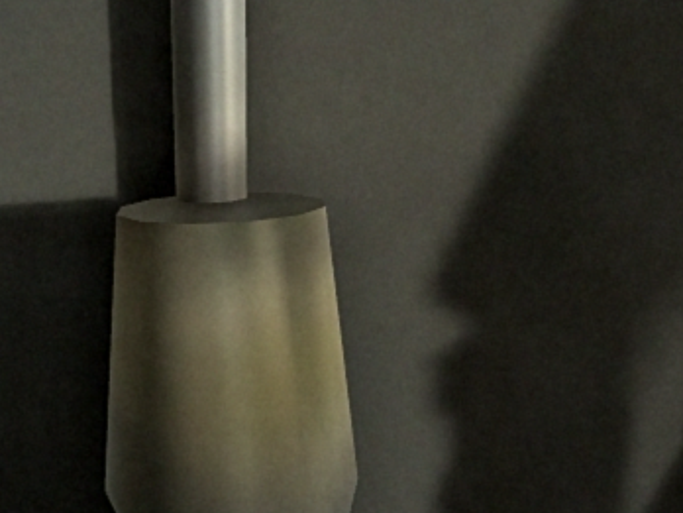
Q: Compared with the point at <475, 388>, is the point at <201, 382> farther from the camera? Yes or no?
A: No.
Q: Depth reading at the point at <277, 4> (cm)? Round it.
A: Roughly 9 cm.
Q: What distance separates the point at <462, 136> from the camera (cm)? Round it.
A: Roughly 10 cm.
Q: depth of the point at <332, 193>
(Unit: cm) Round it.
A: Roughly 10 cm.
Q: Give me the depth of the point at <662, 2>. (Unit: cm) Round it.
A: Roughly 10 cm.
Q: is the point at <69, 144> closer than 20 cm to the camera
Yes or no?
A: Yes.
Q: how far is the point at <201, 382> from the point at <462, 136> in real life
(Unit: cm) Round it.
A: Roughly 3 cm.
